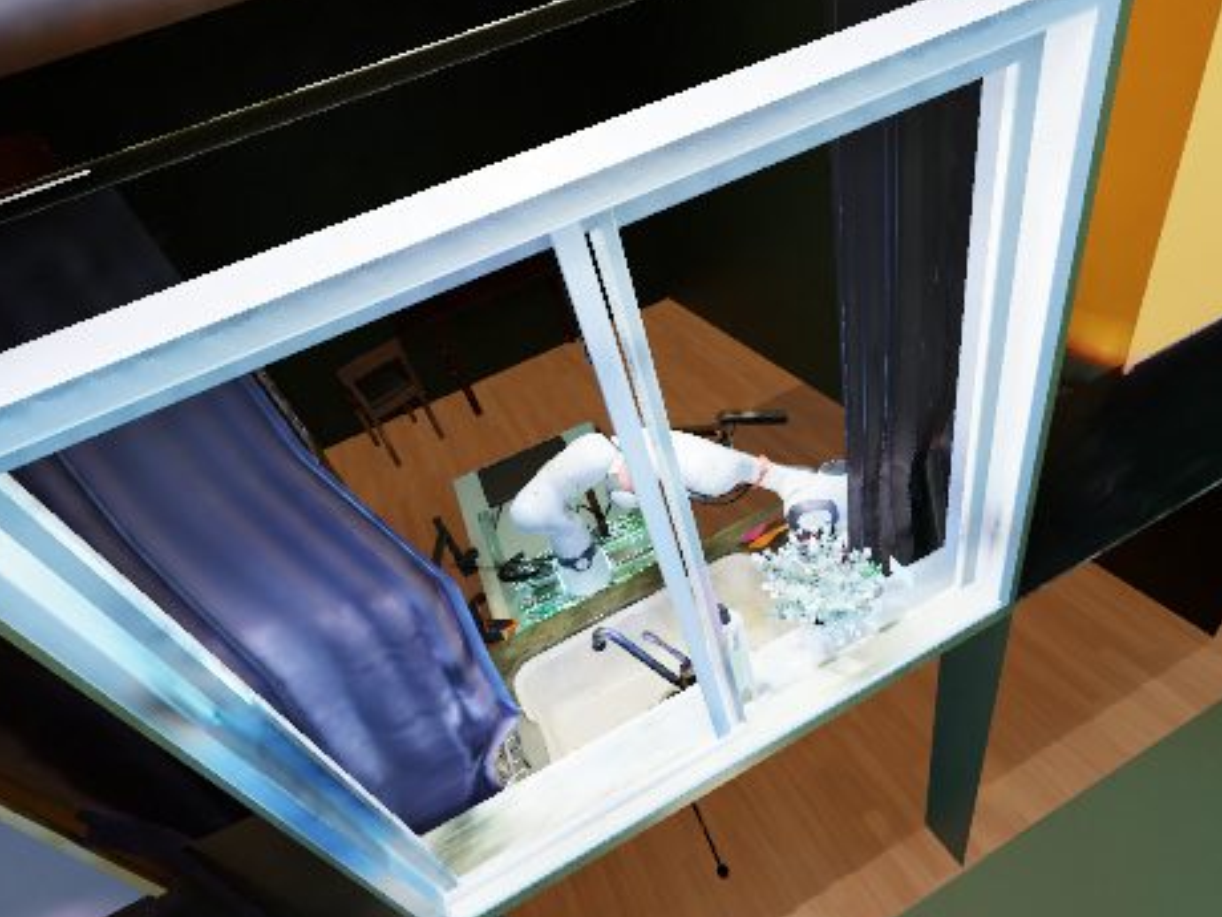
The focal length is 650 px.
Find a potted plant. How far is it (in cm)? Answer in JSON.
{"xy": [824, 615], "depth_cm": 108.5}
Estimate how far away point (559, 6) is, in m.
0.573
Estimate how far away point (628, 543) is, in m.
2.056
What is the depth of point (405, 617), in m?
0.873
